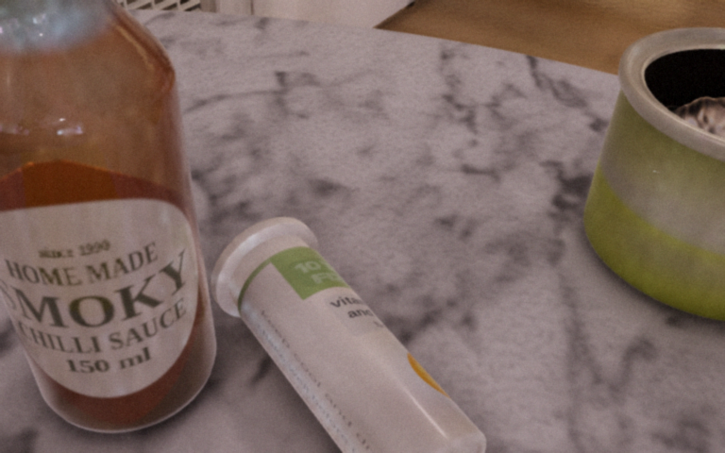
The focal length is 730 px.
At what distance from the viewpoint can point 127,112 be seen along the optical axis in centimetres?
14.2

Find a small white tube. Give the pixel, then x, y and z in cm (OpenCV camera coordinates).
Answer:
[390,408], at (0.7, 4.2, 17.1)

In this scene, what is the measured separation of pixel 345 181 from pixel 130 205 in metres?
0.144

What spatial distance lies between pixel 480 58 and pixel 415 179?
0.114 meters

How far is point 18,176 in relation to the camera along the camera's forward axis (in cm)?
13.9

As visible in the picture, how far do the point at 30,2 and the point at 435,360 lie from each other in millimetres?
146

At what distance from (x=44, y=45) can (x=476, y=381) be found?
14.6cm

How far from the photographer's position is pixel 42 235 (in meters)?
0.149

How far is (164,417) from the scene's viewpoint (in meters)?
0.197

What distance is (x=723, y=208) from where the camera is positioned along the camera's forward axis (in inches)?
8.42

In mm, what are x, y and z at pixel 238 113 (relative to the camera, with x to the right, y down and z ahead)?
(-55, -50, 326)

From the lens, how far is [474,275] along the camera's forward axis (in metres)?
0.251

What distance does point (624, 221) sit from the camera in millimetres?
240

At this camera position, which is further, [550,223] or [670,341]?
[550,223]

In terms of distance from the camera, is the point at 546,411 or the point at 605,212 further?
the point at 605,212

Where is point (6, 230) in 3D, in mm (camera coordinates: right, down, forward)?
(-73, 1, 150)

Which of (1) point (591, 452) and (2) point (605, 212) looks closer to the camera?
(1) point (591, 452)

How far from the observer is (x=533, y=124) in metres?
0.329
